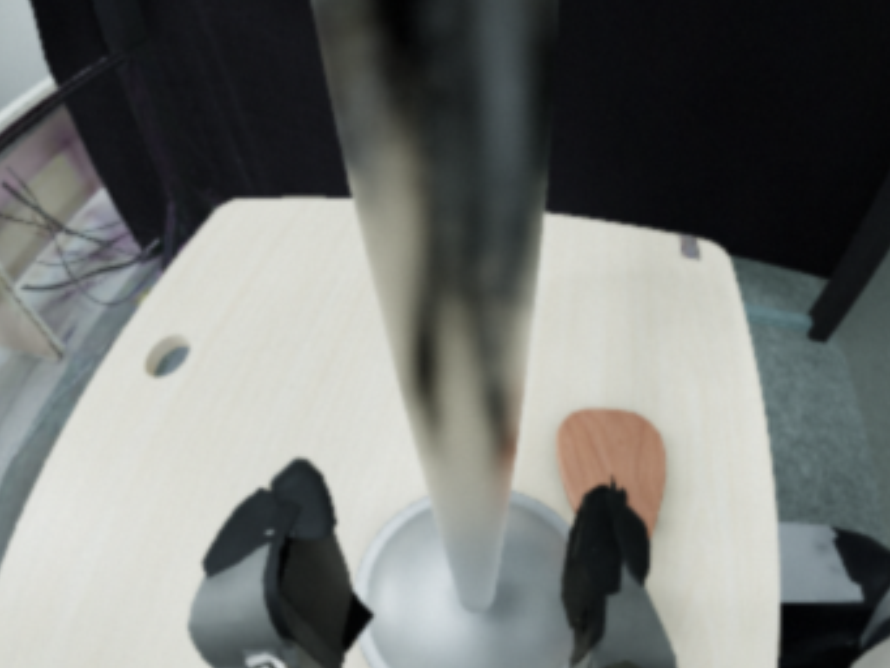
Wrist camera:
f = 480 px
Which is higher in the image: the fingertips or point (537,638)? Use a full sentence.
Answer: The fingertips are higher in the image.
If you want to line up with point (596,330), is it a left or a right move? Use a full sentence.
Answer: The side of the gripper that point (596,330) is on is the right.
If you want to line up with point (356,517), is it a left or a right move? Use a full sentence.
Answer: The side of the gripper that point (356,517) is on is the left.
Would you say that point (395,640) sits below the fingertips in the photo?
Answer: Yes.
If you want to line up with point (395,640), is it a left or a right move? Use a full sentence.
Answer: The side of the gripper that point (395,640) is on is the left.
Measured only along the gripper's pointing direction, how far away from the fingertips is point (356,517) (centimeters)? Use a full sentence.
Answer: The gripper's remaining advance to be level with point (356,517) is 8.7 cm.
